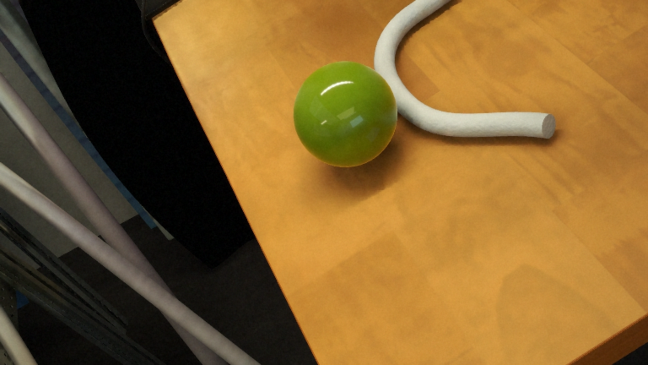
Camera-wise, the spot at pixel (x=263, y=187) or the spot at pixel (x=545, y=170), which is closer?
spot at pixel (x=545, y=170)

How much farther away does the spot at pixel (x=200, y=187) sit than the white rope at (x=391, y=37) (centimeters)? Number only.
126

How far away does the green fruit at (x=332, y=107) sit from the point where this was shot (centimeters)? Number only.
62

Where along the depth axis is the spot at pixel (x=188, y=32), counting from the camera (centimeters)? Number only.
89

Along the viewing direction, how far away is the spot at pixel (x=450, y=202) (centimeters)? Number only.
61

